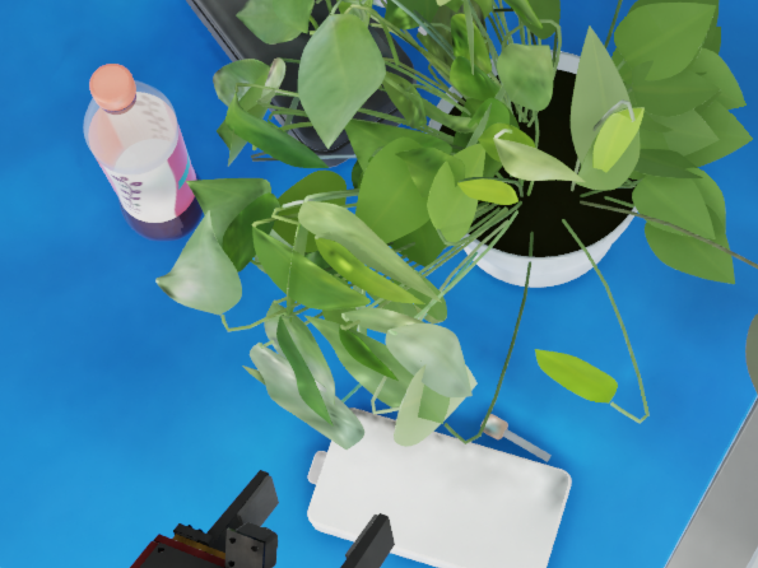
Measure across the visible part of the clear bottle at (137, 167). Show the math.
Real size: about 6.2 cm
Endpoints: (108, 180), (185, 147)
Size in pixels = sqrt((185 - 108)^2 + (180 - 147)^2) = 84 px
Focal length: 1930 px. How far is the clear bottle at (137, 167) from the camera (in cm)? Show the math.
Distance = focal length * real size / size in pixels = 1930 * 6.2 / 84 = 142.5 cm
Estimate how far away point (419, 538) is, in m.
1.41
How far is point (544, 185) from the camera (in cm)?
142.0
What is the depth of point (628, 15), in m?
1.35
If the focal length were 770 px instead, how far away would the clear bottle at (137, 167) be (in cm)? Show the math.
Distance = focal length * real size / size in pixels = 770 * 6.2 / 84 = 56.8 cm
